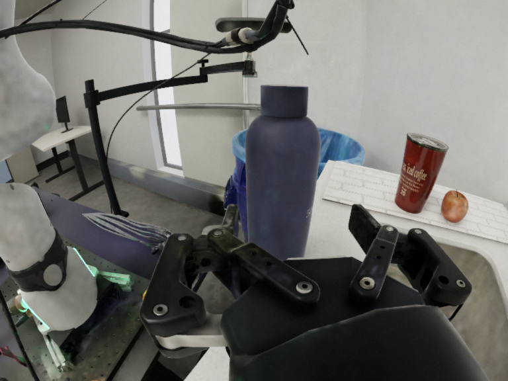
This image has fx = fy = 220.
Q1. How far left or right of the fingertips is the red apple at 456,208? Reply in plain English.
A1. Approximately 359 millimetres right.

Q2. How far the fingers are from the dark red tumbler at 421,173? Reply in plain English.
A2. 310 millimetres in a straight line.

Q3. Sideways move to line up with the dark blue bottle at 282,231, please. Reply in plain English.
A3. 4 millimetres left.

Q4. On the wrist camera, does the arm need to shift up or down to be pointed dead at the dark blue bottle at 282,231? Reply in plain English.
A4. It's down.

